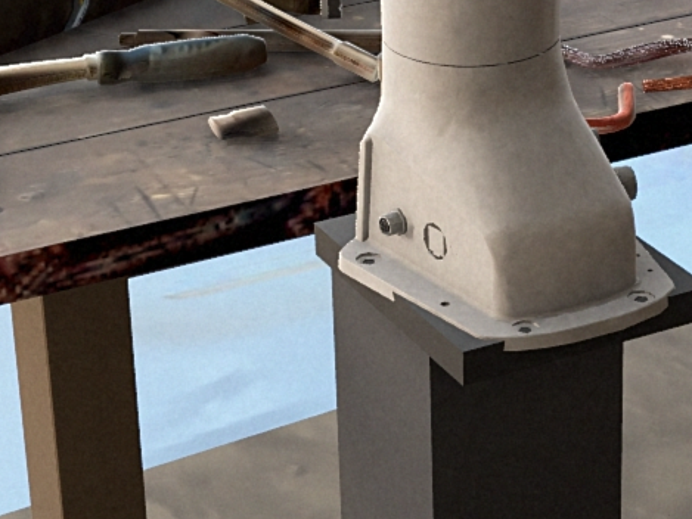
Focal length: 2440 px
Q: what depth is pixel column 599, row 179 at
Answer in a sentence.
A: Pixel column 599, row 179 sits 4.8 feet from the camera.
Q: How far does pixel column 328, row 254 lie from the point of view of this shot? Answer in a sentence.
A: The distance from the camera to pixel column 328, row 254 is 5.1 feet.
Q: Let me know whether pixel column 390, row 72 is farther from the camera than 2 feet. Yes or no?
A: yes
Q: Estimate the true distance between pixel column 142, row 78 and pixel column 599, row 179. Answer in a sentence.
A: The distance from pixel column 142, row 78 to pixel column 599, row 179 is 1.6 feet.
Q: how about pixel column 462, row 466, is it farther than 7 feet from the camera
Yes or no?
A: no
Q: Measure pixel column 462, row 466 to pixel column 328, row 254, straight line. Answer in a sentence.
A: In the real scene, pixel column 462, row 466 and pixel column 328, row 254 are separated by 0.5 feet, point to point.
